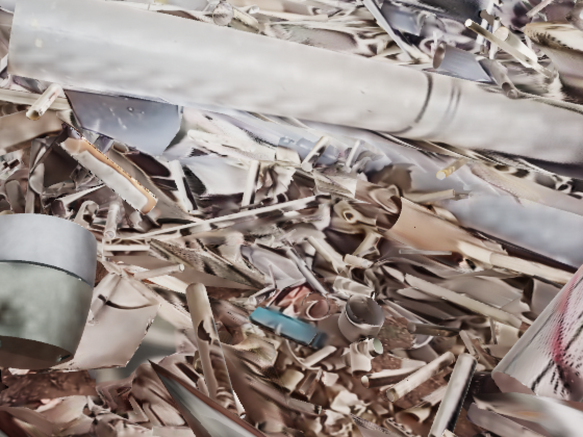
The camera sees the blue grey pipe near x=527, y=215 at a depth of 4.8 feet.
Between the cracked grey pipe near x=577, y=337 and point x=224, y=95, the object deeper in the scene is point x=224, y=95.
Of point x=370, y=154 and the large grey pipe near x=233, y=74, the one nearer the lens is the large grey pipe near x=233, y=74.
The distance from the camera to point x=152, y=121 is 4.5 feet.
